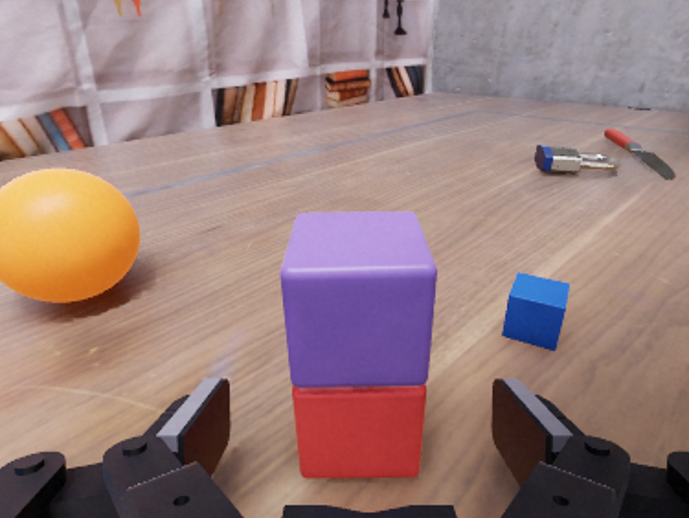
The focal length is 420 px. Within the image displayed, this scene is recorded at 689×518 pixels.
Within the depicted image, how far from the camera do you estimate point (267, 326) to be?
0.742 feet

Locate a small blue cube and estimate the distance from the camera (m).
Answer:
(526, 318), 0.202 m

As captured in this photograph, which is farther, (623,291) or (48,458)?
(623,291)

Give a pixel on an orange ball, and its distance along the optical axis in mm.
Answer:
(70, 219), 212 mm

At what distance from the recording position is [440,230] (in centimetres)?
32.9

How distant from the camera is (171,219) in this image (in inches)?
14.21

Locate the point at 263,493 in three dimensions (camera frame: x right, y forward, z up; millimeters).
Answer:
(-27, 145, -78)

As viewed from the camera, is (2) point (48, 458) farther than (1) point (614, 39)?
No

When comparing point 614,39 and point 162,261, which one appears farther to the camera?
point 614,39

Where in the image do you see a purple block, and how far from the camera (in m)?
(327, 272), 0.109 m

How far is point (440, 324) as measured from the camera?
0.734 feet

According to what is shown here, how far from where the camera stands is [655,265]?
0.273m

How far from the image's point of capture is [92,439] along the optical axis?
16.6cm

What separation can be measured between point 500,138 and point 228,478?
59.5 cm

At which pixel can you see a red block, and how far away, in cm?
(335, 416), 13.3 cm

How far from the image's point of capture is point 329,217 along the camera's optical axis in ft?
0.454

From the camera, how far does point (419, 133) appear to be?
0.660 meters

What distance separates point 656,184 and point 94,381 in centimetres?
49.7

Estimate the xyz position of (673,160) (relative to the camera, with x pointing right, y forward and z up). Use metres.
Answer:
(0.392, 0.492, 0.118)

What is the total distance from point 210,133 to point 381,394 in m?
0.655

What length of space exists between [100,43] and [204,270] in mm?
501
